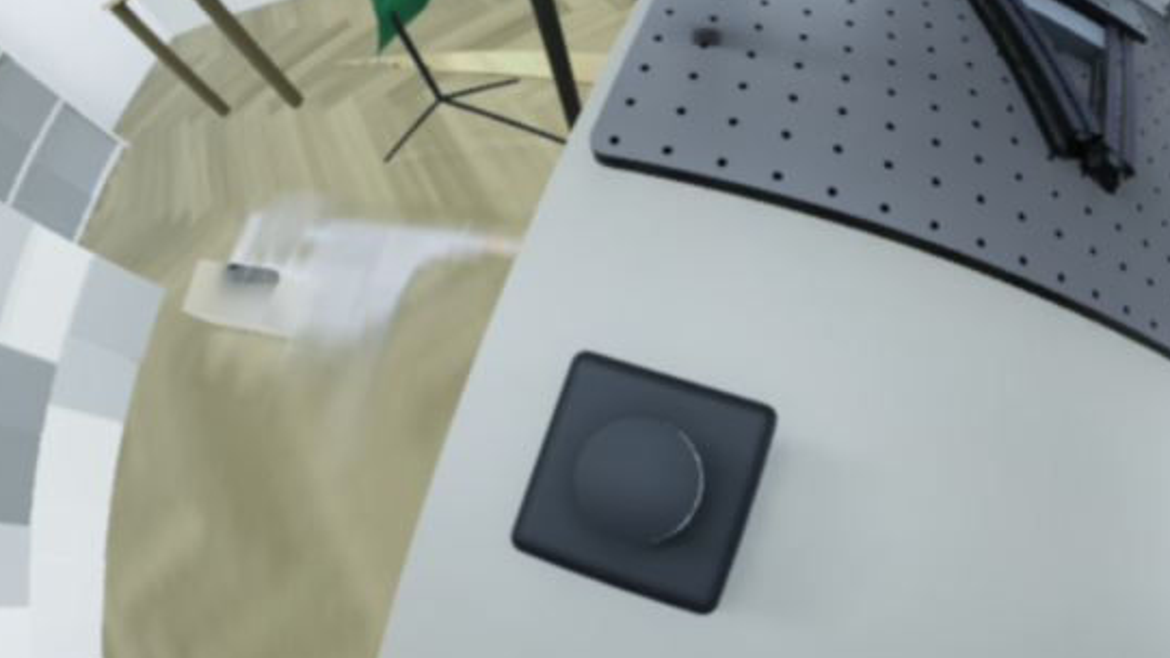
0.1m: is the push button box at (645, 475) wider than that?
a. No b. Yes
a.

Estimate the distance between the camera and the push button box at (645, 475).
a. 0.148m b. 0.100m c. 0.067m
a.

